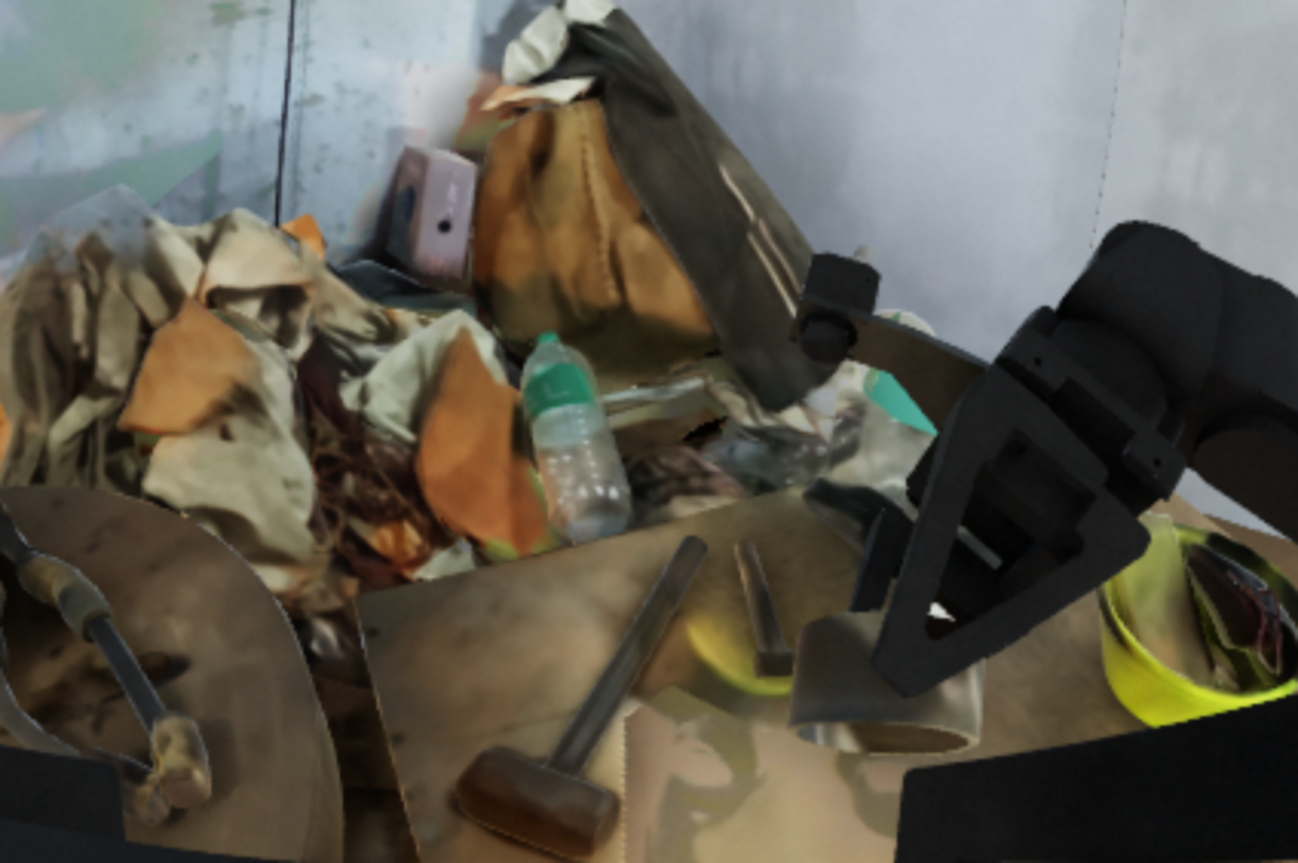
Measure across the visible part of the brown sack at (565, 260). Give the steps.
Real span ≈ 22.4 cm
Endpoints: (480, 305), (651, 216)
Span in the image = √((651 − 480)² + (305 − 216)²) = 193 px
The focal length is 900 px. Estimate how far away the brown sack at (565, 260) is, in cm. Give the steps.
Depth = focal length × real span ÷ span in the image = 900 × 22.4 ÷ 193 = 104.5 cm
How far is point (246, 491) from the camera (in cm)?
71.9
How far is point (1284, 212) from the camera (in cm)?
100.9
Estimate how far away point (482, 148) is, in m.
1.244
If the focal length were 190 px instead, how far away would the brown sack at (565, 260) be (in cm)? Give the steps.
Depth = focal length × real span ÷ span in the image = 190 × 22.4 ÷ 193 = 22.1 cm
